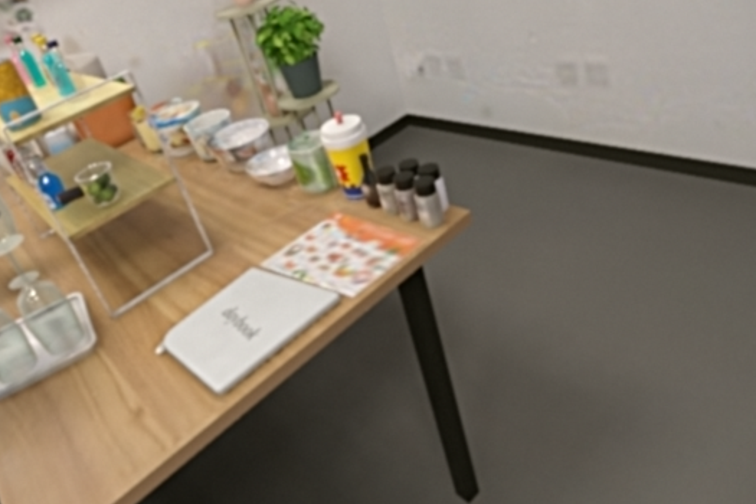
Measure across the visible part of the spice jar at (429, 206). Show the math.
True size ≈ 9.2 cm
Edges: (422, 175), (435, 228)
Apparent size = √((435 − 422)² + (228 − 175)²) = 55 px
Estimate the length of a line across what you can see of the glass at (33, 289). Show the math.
True size ≈ 20.9 cm
Edges: (4, 239), (69, 351)
Apparent size = √((69 − 4)² + (351 − 239)²) = 129 px
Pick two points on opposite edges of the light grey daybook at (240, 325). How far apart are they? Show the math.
True size ≈ 21.5 cm
Edges: (187, 369), (298, 280)
Apparent size = √((298 − 187)² + (369 − 280)²) = 142 px
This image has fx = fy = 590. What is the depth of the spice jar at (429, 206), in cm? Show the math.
Distance from the camera = focal length × true size / apparent size = 590 × 9.2 / 55 = 98.7 cm
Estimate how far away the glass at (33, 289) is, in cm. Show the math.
Distance from the camera = focal length × true size / apparent size = 590 × 20.9 / 129 = 95.6 cm
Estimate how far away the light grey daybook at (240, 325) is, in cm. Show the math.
Distance from the camera = focal length × true size / apparent size = 590 × 21.5 / 142 = 89.3 cm
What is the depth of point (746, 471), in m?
1.24
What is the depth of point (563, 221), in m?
2.14
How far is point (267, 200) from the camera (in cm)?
124.4
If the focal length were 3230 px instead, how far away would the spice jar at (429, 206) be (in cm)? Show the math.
Distance from the camera = focal length × true size / apparent size = 3230 × 9.2 / 55 = 540.3 cm
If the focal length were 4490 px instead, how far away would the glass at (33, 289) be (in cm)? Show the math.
Distance from the camera = focal length × true size / apparent size = 4490 × 20.9 / 129 = 727.4 cm
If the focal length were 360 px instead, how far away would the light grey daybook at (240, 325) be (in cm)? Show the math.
Distance from the camera = focal length × true size / apparent size = 360 × 21.5 / 142 = 54.5 cm
